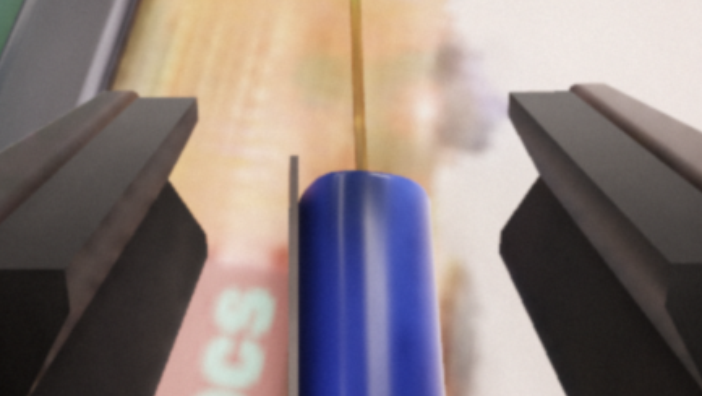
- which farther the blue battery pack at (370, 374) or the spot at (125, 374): the blue battery pack at (370, 374)
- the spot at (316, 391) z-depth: 105 mm
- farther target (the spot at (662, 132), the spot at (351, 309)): the spot at (351, 309)
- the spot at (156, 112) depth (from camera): 95 mm
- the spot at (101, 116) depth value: 90 mm
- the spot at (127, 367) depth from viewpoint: 73 mm
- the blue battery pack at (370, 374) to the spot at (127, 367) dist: 39 mm
